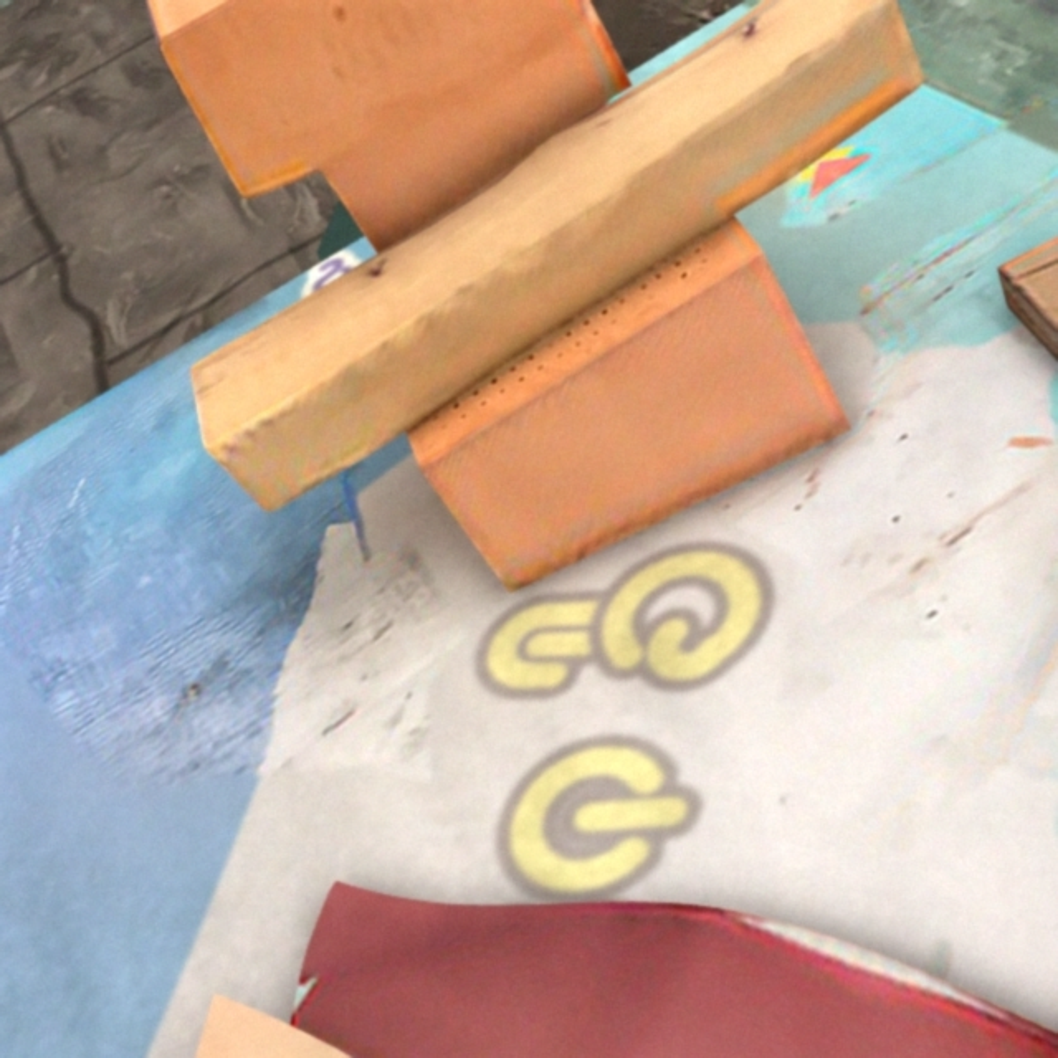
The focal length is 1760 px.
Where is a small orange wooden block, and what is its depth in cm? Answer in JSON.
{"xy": [668, 354], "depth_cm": 46.4}
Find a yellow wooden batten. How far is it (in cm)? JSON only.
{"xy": [777, 85], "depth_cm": 44.9}
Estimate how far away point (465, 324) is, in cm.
46.6
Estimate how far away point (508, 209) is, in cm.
47.1
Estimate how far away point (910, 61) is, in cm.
45.7
